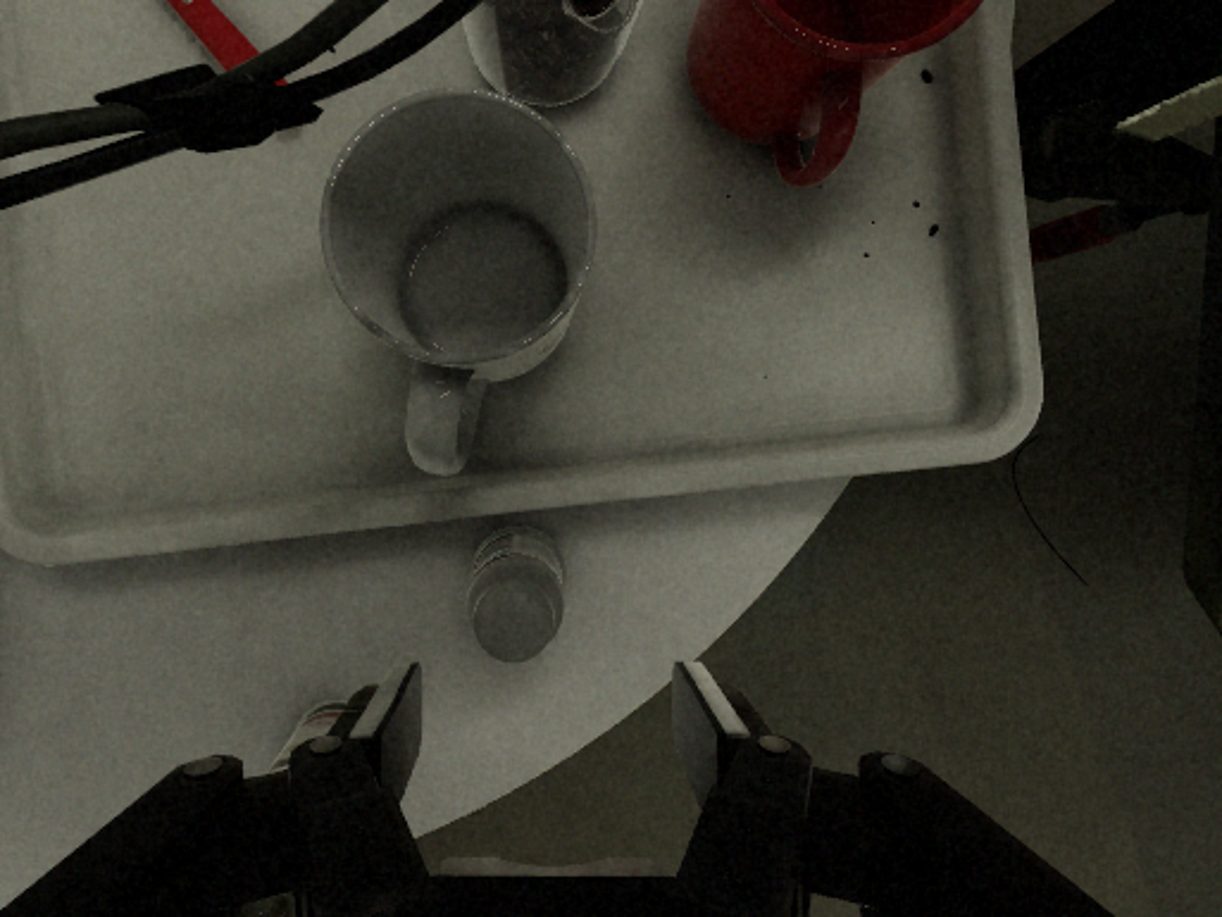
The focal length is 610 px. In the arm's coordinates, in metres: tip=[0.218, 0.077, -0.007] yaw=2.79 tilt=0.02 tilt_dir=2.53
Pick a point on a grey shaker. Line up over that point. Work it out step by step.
Grey shaker: pixel (501, 558)
Where the gripper would land: (543, 620)
Error right in the image ≈ -0.016 m
Error up in the image ≈ 0.017 m
Image right, in the arm's axes = (cos(yaw), sin(yaw)) = (cos(2.79), sin(2.79)) = (-0.939, 0.344)
Image up, in the arm's axes = (-sin(yaw), cos(yaw)) = (-0.344, -0.939)
Move = error right × image right + error up × image up = -0.016 × (-0.939, 0.344) + 0.017 × (-0.344, -0.939) = (0.009, -0.021) m
Goal = tip + move = (0.218, 0.077) + (0.009, -0.021) = (0.227, 0.056) m
Length of the move = √(0.009² + (-0.021)²) = 0.023 m
Lined up before moving (within 0.02 m)? 0.023 ≥ 0.02, so no
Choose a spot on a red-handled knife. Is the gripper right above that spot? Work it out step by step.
Red-handled knife: pixel (229, 36)
Where the gripper would land: (543, 620)
Error right in the image ≈ -0.133 m
Error up in the image ≈ 0.232 m
Image right, in the arm's axes = (cos(yaw), sin(yaw)) = (cos(2.79), sin(2.79)) = (-0.939, 0.344)
Image up, in the arm's axes = (-sin(yaw), cos(yaw)) = (-0.344, -0.939)
Move = error right × image right + error up × image up = -0.133 × (-0.939, 0.344) + 0.232 × (-0.344, -0.939) = (0.045, -0.264) m
Goal = tip + move = (0.218, 0.077) + (0.045, -0.264) = (0.263, -0.187) m
Length of the move = √(0.045² + (-0.264)²) = 0.268 m
Lined up (within 0.02 m)? 0.268 ≥ 0.02, so no
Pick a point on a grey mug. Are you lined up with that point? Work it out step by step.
Grey mug: pixel (472, 256)
Where the gripper would land: (543, 620)
Error right in the image ≈ -0.030 m
Error up in the image ≈ 0.141 m
Image right, in the arm's axes = (cos(yaw), sin(yaw)) = (cos(2.79), sin(2.79)) = (-0.939, 0.344)
Image up, in the arm's axes = (-sin(yaw), cos(yaw)) = (-0.344, -0.939)
Move = error right × image right + error up × image up = -0.030 × (-0.939, 0.344) + 0.141 × (-0.344, -0.939) = (-0.020, -0.143) m
Goal = tip + move = (0.218, 0.077) + (-0.020, -0.143) = (0.198, -0.066) m
Length of the move = √((-0.020)² + (-0.143)²) = 0.144 m
Lined up (within 0.02 m)? 0.144 ≥ 0.02, so no
